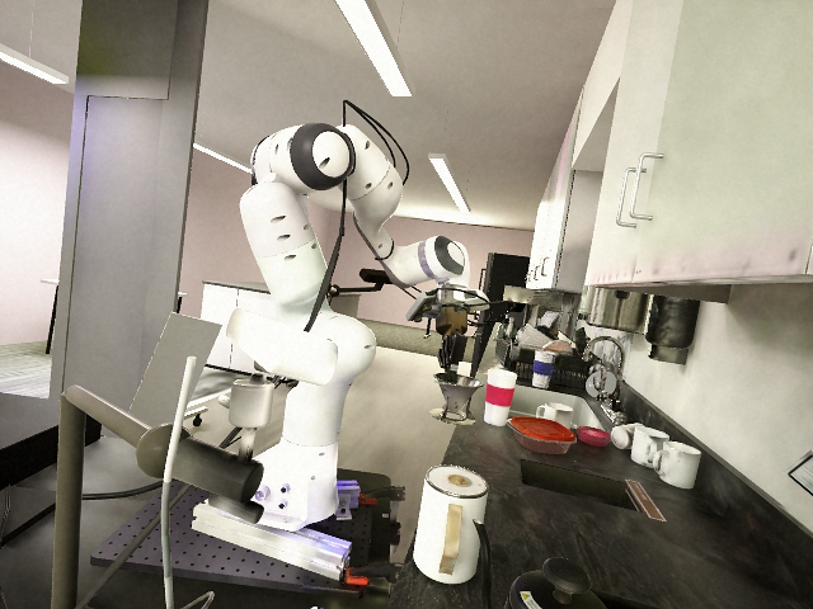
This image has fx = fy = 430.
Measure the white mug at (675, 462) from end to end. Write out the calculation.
True size ≈ 11.4 cm
Edges: (670, 484), (681, 442)
Size in pixels = √((681 - 670)² + (484 - 442)²) = 43 px
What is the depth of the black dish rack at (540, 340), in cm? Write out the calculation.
True size ≈ 51.3 cm
Edges: (498, 337), (596, 356)
Size in pixels = √((596 - 498)² + (356 - 337)²) = 100 px
Distance = focal length × true size / size in pixels = 430 × 51.3 / 100 = 220.6 cm
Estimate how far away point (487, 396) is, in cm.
131.6
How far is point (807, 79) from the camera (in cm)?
33.7
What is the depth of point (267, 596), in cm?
67.8
